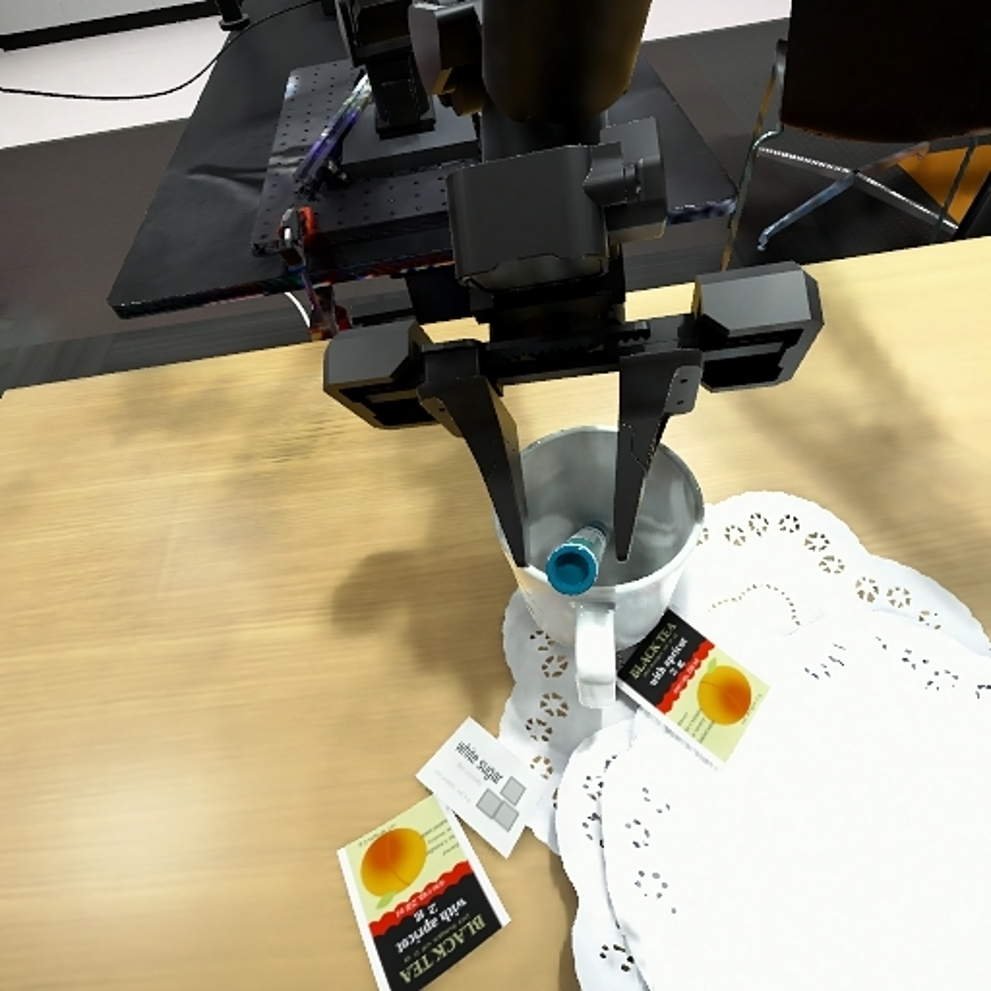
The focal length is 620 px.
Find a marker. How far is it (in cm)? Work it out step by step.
Location: (564, 570)
Opposite edges: (561, 543), (595, 578)
Apparent size = sqrt((595 - 561)^2 + (578 - 543)^2) = 49 px
Real size ≈ 1.8 cm
Distance = focal length * real size / apparent size = 620 * 1.8 / 49 = 22.8 cm
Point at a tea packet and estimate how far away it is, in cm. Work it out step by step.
Location: (413, 854)
Opposite edges: (360, 927), (479, 863)
Apparent size = sqrt((479 - 360)^2 + (927 - 863)^2) = 135 px
Real size ≈ 5.7 cm
Distance = focal length * real size / apparent size = 620 * 5.7 / 135 = 26.2 cm
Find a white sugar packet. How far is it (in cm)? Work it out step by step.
Location: (471, 784)
Opposite edges: (443, 745), (528, 820)
Apparent size = sqrt((528 - 443)^2 + (820 - 745)^2) = 113 px
Real size ≈ 5.3 cm
Distance = focal length * real size / apparent size = 620 * 5.3 / 113 = 29.1 cm
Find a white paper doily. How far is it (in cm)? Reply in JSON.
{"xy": [720, 564], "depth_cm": 35.2}
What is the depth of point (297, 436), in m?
0.46
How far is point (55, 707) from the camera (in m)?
0.35
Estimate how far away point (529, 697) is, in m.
0.32
